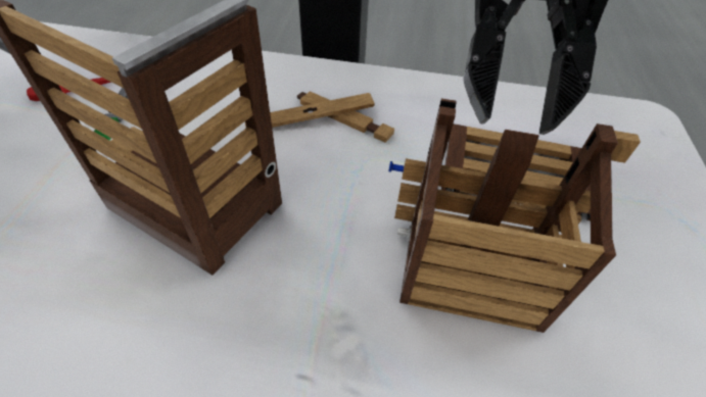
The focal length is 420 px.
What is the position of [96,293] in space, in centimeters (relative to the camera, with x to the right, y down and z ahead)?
(-22.8, 8.4, 38.1)

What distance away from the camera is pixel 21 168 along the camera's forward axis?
47.3cm

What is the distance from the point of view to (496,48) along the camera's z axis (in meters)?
0.33

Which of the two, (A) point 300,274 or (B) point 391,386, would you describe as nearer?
(B) point 391,386

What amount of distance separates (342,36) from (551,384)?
0.89 meters

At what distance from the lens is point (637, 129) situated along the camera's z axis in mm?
564

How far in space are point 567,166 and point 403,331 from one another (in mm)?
285

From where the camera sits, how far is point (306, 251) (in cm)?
41.8

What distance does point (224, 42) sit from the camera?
27.9 centimetres

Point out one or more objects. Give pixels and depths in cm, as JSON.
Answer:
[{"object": "slatted wooden container", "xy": [523, 275], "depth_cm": 31.5}, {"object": "slatted wooden structure", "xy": [187, 194], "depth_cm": 31.4}, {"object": "long slat", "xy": [299, 114], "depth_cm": 53.4}]

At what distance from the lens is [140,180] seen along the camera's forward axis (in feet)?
1.17

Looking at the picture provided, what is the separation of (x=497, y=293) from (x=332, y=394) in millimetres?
153

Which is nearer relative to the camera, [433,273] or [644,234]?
[433,273]

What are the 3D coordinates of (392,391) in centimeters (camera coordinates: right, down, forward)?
(3.2, 15.3, 33.7)

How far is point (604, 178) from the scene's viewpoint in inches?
11.84

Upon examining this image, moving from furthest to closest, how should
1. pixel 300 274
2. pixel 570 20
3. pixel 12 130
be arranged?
pixel 12 130 > pixel 300 274 > pixel 570 20

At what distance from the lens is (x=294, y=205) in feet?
1.49

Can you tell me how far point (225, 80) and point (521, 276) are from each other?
0.851 ft
